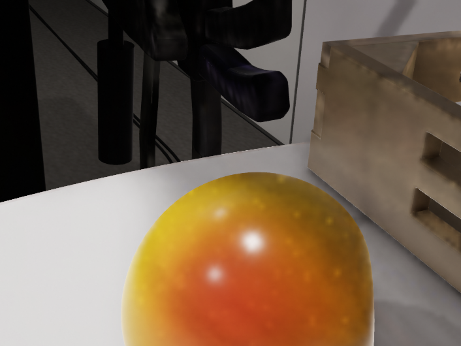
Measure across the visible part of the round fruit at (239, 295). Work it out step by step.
Actual span ≈ 5.0 cm
Endpoints: (122, 295), (373, 295)
Span in the image = 373 − 122 = 251 px
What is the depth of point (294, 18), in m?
1.82
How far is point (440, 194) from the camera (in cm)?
21.9
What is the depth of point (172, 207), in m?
0.14
